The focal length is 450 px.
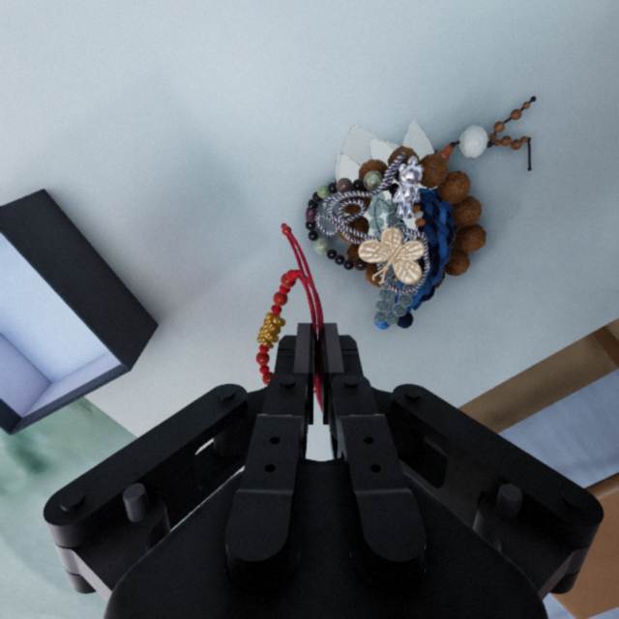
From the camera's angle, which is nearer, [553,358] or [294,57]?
[294,57]

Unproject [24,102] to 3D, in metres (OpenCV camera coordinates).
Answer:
(-0.168, -0.122, 0.266)

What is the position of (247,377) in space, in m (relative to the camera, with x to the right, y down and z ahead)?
(-0.049, 0.054, 0.355)

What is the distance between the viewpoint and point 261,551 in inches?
3.26

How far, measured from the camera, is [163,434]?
12.1 cm

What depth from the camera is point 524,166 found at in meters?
0.279

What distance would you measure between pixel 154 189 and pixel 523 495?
266 millimetres

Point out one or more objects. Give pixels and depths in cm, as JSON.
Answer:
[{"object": "beige butterfly ornament", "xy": [384, 250], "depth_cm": 26.4}, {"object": "brown bead bracelet", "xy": [448, 183], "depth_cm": 26.9}, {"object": "red cord bracelet", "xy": [262, 359], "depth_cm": 20.4}]

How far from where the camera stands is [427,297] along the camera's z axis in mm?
288

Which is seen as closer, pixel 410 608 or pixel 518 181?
pixel 410 608

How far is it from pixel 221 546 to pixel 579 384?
3.188 ft

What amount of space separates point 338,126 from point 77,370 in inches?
10.12

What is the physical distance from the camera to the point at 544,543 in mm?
101

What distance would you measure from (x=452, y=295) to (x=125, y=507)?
10.47 inches

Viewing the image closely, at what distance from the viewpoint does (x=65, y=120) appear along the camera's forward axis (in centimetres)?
27.1

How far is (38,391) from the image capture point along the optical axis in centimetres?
33.7

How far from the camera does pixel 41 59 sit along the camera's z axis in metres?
0.256
